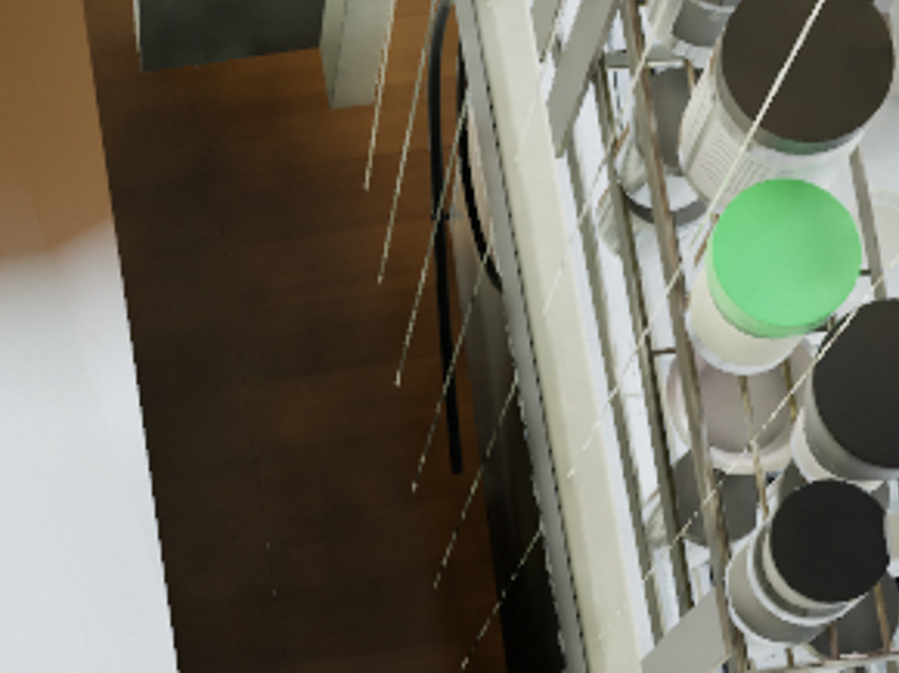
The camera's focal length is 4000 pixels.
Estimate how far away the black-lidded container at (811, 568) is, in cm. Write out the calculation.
Real size ~ 4.3 cm
Endpoints: (764, 521), (850, 607)
Size in the image = sqrt((850 - 764)**2 + (607 - 521)**2) = 122 px
Distance = focal length * real size / size in the image = 4000 * 4.3 / 122 = 141.0 cm
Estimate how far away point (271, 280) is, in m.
3.249
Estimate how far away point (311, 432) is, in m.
3.222
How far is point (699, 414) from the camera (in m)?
1.580
